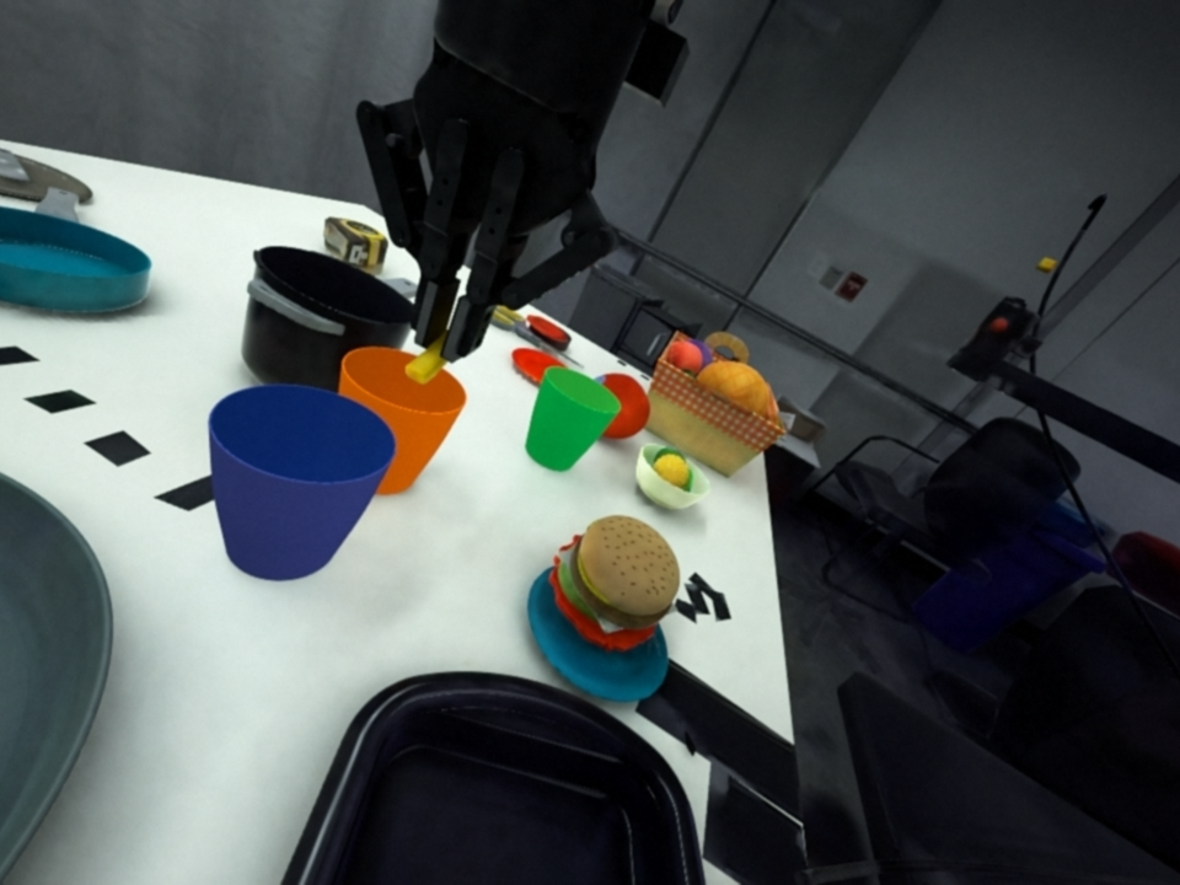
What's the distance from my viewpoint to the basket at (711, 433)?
approximately 0.613m
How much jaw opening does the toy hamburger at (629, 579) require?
approximately 0.077m
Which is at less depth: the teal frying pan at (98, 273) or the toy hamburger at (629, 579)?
the toy hamburger
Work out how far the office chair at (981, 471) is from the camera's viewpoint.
approximately 1.496m
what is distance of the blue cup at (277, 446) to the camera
approximately 0.256m
